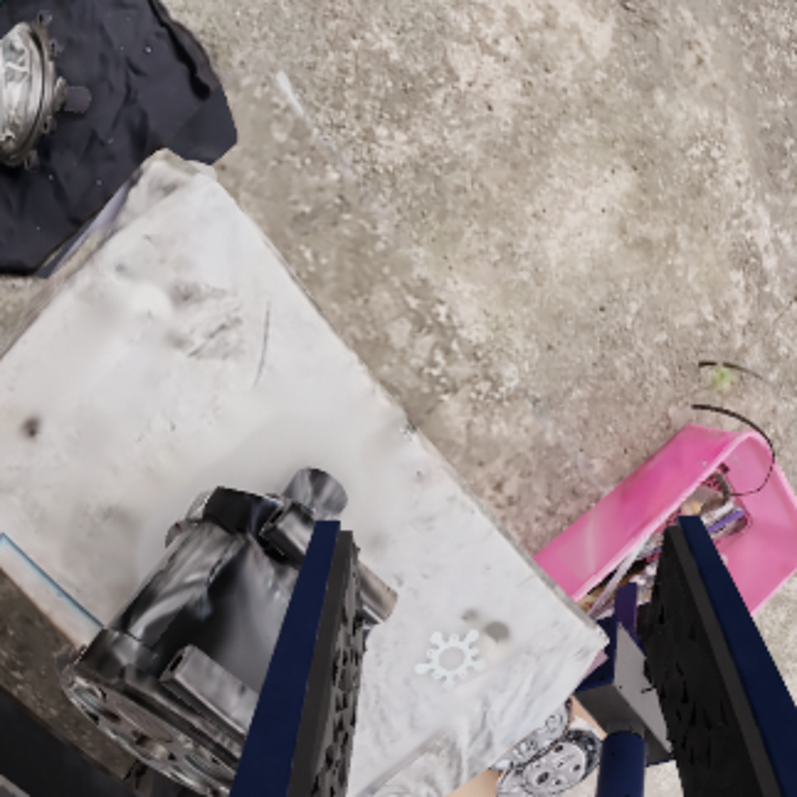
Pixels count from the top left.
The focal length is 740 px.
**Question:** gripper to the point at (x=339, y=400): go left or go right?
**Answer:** left

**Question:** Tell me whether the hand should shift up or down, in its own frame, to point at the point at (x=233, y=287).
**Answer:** down

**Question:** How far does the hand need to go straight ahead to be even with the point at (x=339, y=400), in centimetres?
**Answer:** 34.3 cm

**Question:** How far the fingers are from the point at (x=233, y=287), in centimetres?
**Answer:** 38.8 cm

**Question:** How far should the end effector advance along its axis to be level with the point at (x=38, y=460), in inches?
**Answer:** 10.9 in

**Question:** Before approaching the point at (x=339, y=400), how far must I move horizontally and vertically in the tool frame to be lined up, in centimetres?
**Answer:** left: 8.6 cm; down: 15.5 cm

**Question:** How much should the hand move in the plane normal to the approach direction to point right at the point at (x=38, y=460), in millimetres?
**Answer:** left: 286 mm; down: 171 mm

